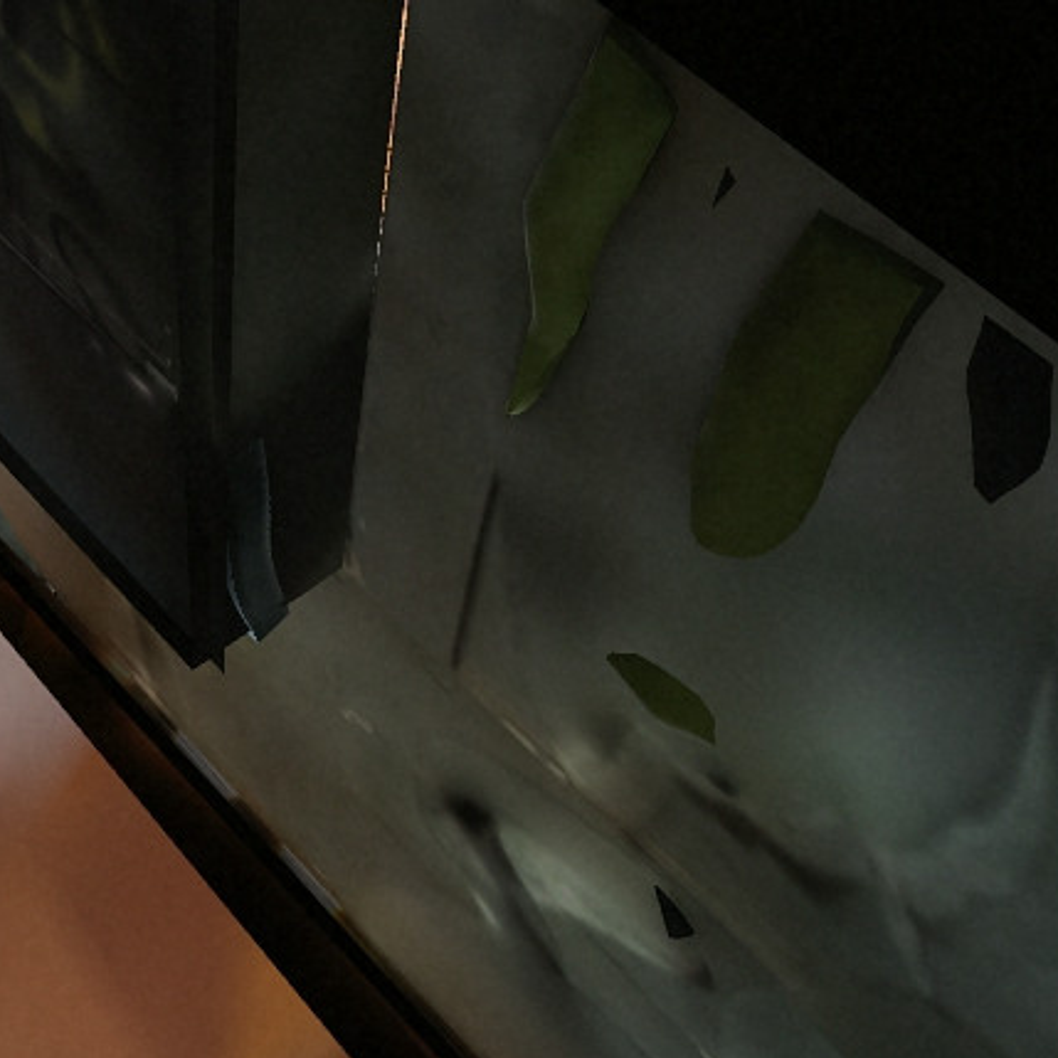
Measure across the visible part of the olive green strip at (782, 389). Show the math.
True size ~ 7.2 cm
Edge pixels: (725, 355), (848, 428)
Size in pixels = sqrt((848 - 725)**2 + (428 - 355)**2) = 143 px
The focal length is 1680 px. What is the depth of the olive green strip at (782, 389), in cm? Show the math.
Depth = focal length * true size / size in pixels = 1680 * 7.2 / 143 = 84.6 cm
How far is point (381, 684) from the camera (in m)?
1.456
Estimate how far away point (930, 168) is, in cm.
67.8
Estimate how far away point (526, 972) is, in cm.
154.5
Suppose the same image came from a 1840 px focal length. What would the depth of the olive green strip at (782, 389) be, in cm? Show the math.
Depth = focal length * true size / size in pixels = 1840 * 7.2 / 143 = 92.6 cm
